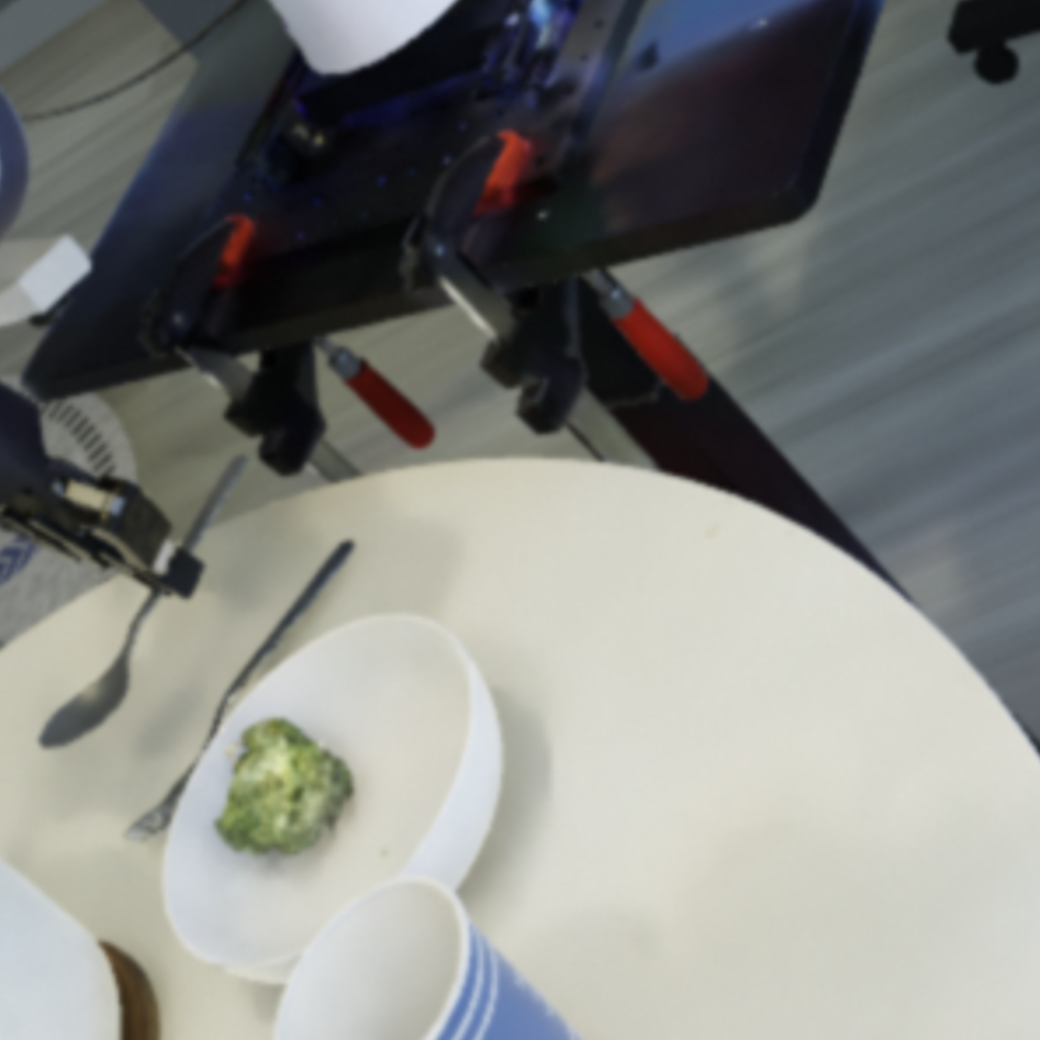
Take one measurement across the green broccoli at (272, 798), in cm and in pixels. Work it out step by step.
Physical size ≈ 6.1 cm
Opposite edges: (234, 850), (315, 742)
Size in the image = √((315 − 234)² + (850 − 742)²) = 135 px
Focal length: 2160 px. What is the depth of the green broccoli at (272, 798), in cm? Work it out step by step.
Depth = focal length × physical size / size in the image = 2160 × 6.1 / 135 = 97.6 cm
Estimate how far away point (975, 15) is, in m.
2.31
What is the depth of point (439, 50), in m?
1.20
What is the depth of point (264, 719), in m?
0.99
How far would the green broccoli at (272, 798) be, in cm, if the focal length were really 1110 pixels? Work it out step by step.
Depth = focal length × physical size / size in the image = 1110 × 6.1 / 135 = 50.2 cm
